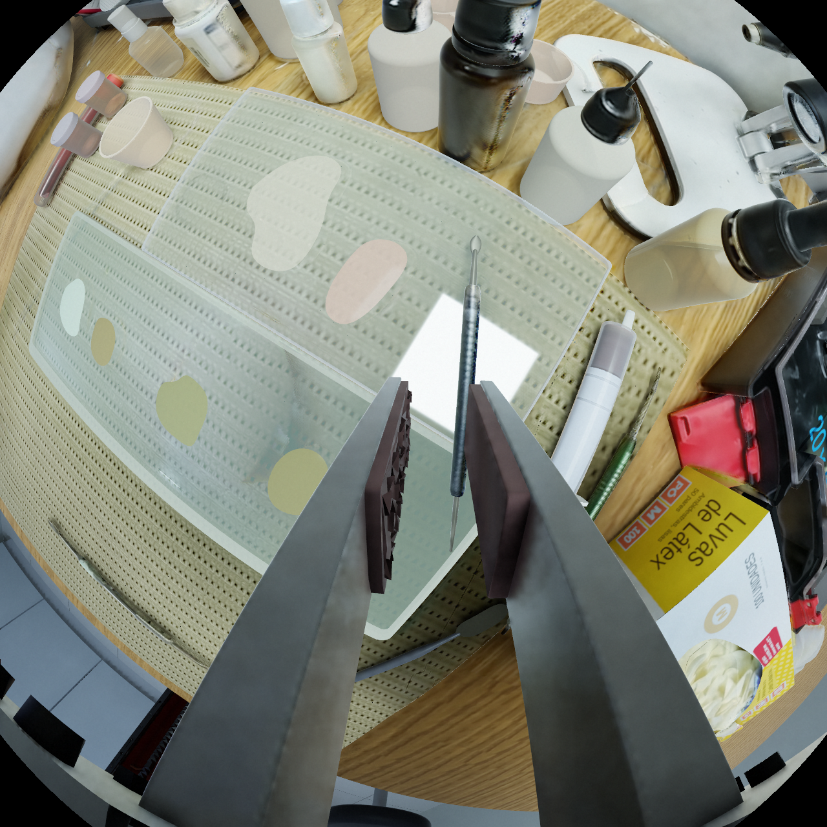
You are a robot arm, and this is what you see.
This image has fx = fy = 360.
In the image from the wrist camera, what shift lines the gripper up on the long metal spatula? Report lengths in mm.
20 millimeters to the right, 109 millimeters down

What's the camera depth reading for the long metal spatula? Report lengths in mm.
145 millimeters

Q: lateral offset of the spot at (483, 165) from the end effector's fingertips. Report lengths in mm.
18 millimeters to the right

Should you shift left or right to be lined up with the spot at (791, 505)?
right

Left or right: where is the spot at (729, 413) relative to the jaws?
right

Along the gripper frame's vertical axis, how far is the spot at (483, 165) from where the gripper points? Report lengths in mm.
86 millimeters up

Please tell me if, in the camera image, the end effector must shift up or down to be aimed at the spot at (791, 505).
down

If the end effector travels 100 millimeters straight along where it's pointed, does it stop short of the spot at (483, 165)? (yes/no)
no

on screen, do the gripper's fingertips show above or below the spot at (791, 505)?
above

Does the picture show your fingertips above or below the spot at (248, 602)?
above

